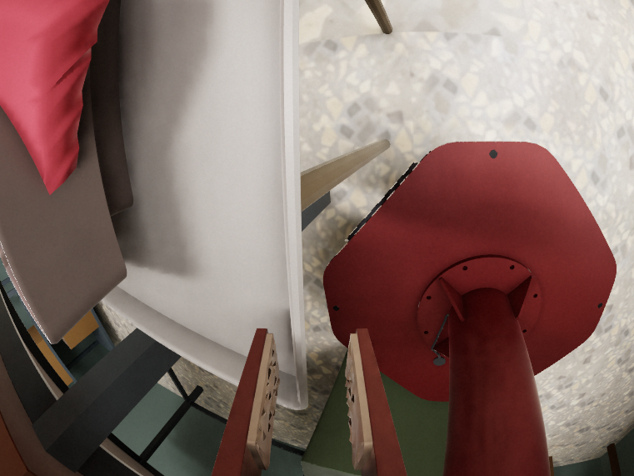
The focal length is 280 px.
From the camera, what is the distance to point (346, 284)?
20.50 inches

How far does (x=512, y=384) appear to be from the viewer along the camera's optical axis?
0.765 ft

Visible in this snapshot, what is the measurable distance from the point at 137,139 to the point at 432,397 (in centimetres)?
75.8

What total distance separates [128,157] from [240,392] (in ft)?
0.331

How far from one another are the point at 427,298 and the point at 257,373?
18.01 inches

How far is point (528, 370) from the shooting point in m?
0.252

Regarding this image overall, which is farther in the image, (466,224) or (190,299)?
(466,224)

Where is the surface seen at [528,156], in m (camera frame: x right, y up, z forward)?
(0.317, 0.122, 0.314)

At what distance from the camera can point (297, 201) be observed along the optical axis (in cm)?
6.2

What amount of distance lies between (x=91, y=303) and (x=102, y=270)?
0.012m

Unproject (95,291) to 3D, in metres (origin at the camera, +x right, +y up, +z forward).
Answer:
(-0.074, -0.018, 0.070)

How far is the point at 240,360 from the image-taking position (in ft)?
0.388

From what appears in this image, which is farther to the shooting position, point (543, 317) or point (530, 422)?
point (543, 317)

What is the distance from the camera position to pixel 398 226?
1.435 feet

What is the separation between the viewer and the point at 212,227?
0.302 ft

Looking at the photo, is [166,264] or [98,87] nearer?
[98,87]

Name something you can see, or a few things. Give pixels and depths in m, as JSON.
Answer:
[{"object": "small grey-topped stand", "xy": [338, 172], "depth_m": 0.246}]

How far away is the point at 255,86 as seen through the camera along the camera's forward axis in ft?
0.216
